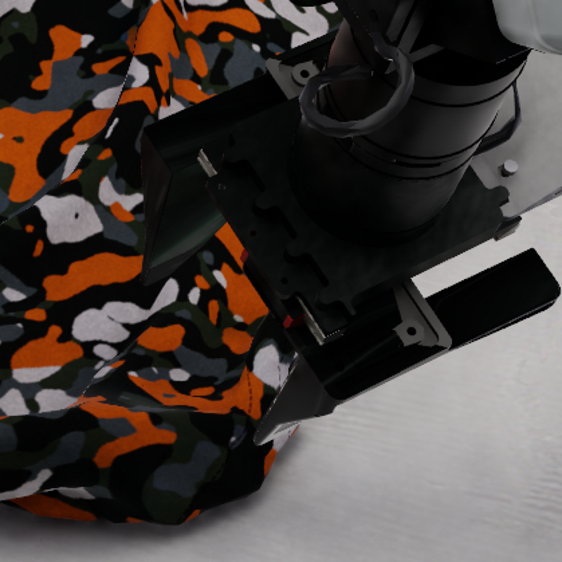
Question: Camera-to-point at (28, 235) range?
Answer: From the lens, the point at (28, 235) is about 109.0 cm away.

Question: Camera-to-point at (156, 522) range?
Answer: From the lens, the point at (156, 522) is about 100.5 cm away.

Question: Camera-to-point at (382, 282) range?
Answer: From the lens, the point at (382, 282) is about 85.6 cm away.

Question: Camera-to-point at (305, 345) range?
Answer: From the lens, the point at (305, 345) is about 85.7 cm away.

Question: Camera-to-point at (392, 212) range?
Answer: From the lens, the point at (392, 212) is about 84.0 cm away.

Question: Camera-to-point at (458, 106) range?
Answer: From the lens, the point at (458, 106) is about 78.1 cm away.

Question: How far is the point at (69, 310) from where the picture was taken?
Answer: Measured from the camera, the point at (69, 310) is 107.7 cm away.

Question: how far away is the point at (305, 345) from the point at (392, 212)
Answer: The point at (305, 345) lies at a distance from the point at (392, 212) of about 5.5 cm.

